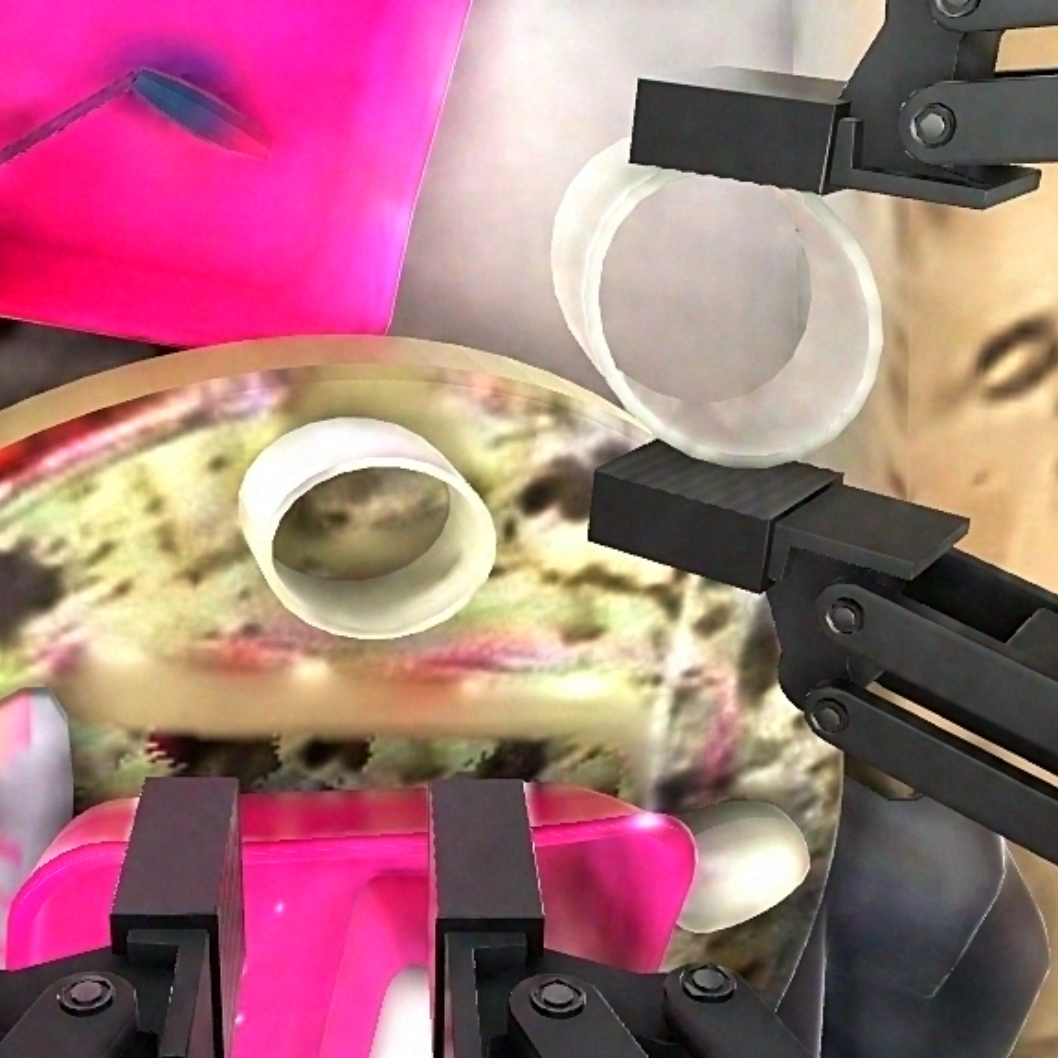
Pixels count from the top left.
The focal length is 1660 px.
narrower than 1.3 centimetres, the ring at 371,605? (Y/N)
N

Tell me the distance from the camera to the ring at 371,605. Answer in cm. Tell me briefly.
24.6 centimetres.

